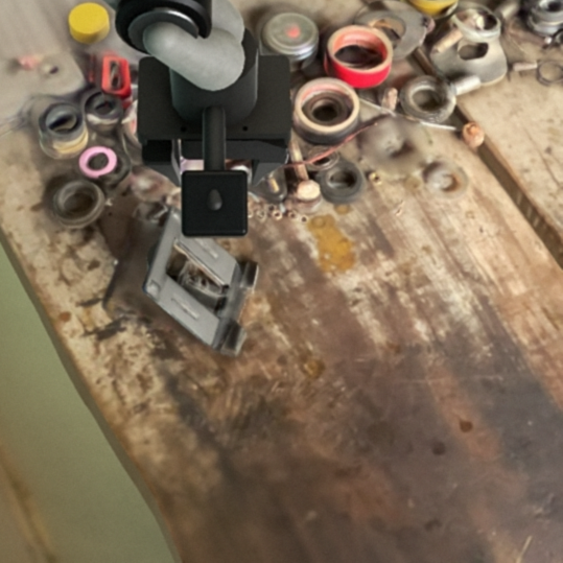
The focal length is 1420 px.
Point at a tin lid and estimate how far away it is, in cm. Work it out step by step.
Location: (284, 34)
Endpoints: (260, 41), (318, 41)
Span in the image = 318 − 260 = 58 px
Physical span ≈ 4.5 cm
Distance = focal length × physical span ÷ span in the image = 1420 × 4.5 ÷ 58 = 110.2 cm
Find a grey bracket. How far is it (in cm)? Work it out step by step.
Location: (182, 266)
Endpoints: (150, 247), (242, 311)
Span in the image = √((242 − 150)² + (311 − 247)²) = 112 px
Physical span ≈ 8.0 cm
Distance = focal length × physical span ÷ span in the image = 1420 × 8.0 ÷ 112 = 101.4 cm
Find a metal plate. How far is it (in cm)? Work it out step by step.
Location: (465, 70)
Endpoints: (431, 57), (500, 45)
Span in the image = √((500 − 431)² + (57 − 45)²) = 70 px
Physical span ≈ 5.6 cm
Distance = focal length × physical span ÷ span in the image = 1420 × 5.6 ÷ 70 = 113.6 cm
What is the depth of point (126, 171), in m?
1.058
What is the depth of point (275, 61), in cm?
95.6
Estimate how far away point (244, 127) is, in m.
0.929
